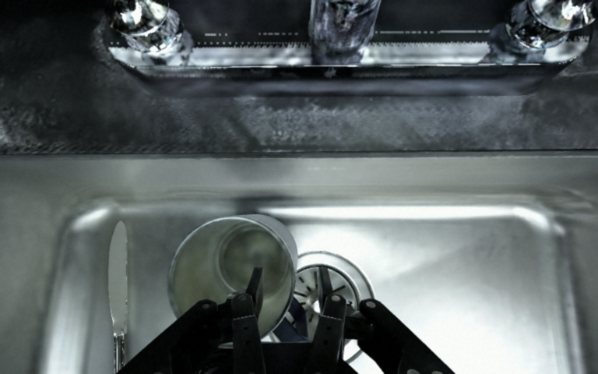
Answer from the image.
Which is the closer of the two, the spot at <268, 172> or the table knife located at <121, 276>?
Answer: spot at <268, 172>
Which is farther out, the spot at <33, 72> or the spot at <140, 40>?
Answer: spot at <33, 72>
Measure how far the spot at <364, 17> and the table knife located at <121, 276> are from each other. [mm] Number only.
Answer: 320
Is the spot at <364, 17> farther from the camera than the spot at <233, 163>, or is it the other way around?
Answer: spot at <233, 163>
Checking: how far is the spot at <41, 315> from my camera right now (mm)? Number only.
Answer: 248
